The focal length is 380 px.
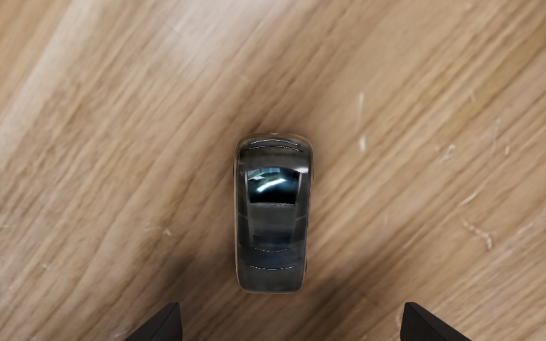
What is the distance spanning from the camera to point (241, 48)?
14.1 cm

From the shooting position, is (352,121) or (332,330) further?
(332,330)

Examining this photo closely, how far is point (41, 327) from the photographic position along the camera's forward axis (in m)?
0.195

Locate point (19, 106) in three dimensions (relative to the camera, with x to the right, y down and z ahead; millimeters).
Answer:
(-100, -25, 150)

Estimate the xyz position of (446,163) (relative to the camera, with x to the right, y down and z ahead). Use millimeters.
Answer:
(72, -3, 157)

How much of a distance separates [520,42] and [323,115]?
75 mm

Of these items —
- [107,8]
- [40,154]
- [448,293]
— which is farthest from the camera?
[448,293]

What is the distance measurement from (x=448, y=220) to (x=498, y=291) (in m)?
0.049

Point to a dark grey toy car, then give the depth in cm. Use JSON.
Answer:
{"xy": [286, 158], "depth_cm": 14.3}

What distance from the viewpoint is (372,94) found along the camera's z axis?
5.77 inches

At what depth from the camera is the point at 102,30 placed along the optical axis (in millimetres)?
139

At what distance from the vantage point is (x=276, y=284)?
0.534ft

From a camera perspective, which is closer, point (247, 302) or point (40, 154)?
point (40, 154)

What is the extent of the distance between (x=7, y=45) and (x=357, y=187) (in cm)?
14.6

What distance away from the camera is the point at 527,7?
13.4 centimetres

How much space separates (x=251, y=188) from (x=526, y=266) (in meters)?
0.136

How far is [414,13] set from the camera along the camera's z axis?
0.135 metres

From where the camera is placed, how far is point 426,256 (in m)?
0.175
